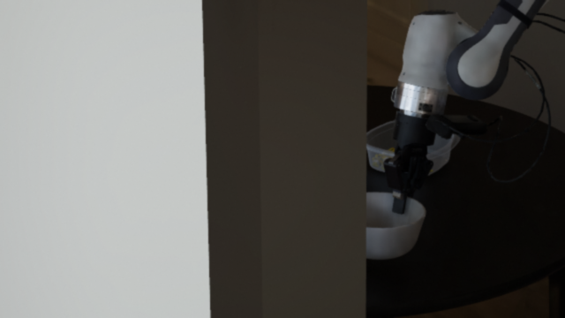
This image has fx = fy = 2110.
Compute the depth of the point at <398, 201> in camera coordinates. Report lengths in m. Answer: 3.68 m.
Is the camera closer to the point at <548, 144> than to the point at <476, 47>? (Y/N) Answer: N
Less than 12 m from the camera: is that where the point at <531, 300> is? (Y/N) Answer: Y
